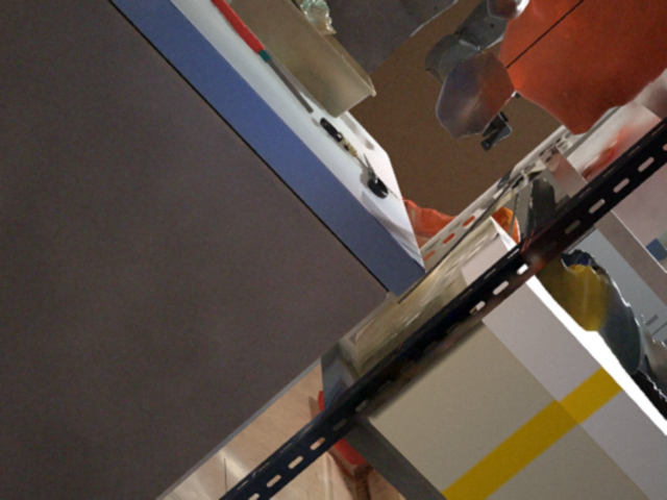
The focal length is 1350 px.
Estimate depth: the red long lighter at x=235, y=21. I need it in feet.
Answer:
7.3
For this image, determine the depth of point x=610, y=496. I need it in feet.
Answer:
6.9
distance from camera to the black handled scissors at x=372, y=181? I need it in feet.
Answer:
7.0
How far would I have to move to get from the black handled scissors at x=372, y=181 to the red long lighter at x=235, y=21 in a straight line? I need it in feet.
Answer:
1.2
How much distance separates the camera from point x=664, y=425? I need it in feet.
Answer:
7.1
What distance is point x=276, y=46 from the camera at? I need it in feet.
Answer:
7.7
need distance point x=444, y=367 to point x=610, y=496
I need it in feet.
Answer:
1.1
